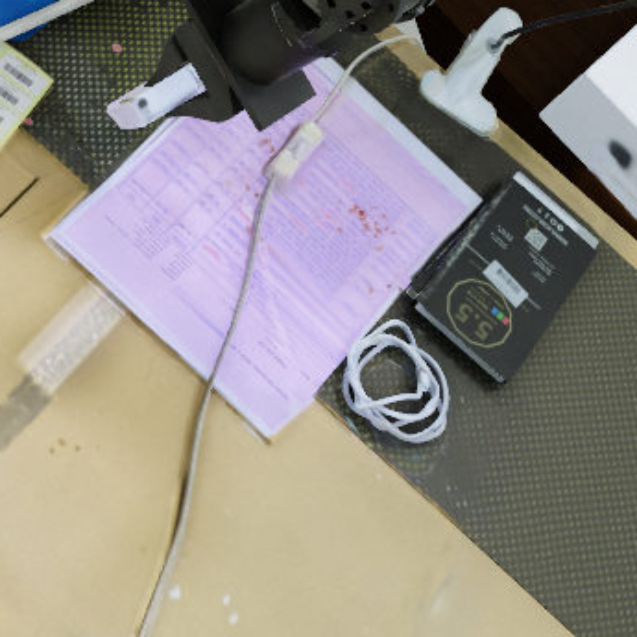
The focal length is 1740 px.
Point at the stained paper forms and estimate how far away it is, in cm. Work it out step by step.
Pixel: (316, 216)
Edge pixels: (264, 218), (380, 317)
Size in the image = sqrt((380 - 264)^2 + (317 - 218)^2) = 153 px
Actual size: about 11.4 cm
Depth = focal length * actual size / size in the image = 1740 * 11.4 / 153 = 129.6 cm
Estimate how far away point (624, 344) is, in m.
1.386
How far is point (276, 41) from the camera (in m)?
1.127
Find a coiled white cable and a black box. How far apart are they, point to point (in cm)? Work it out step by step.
Coiled white cable: pixel (427, 381), depth: about 128.0 cm
Black box: pixel (469, 287), depth: about 133.4 cm
Gap in the image plane: about 7.8 cm
Depth gap = 133.4 - 128.0 = 5.4 cm
Total distance = sqrt(gap in the image plane^2 + depth gap^2) = sqrt(7.8^2 + 5.4^2) = 9.5 cm
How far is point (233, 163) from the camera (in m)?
1.328
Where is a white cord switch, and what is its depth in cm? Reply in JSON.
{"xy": [283, 176], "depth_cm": 132.3}
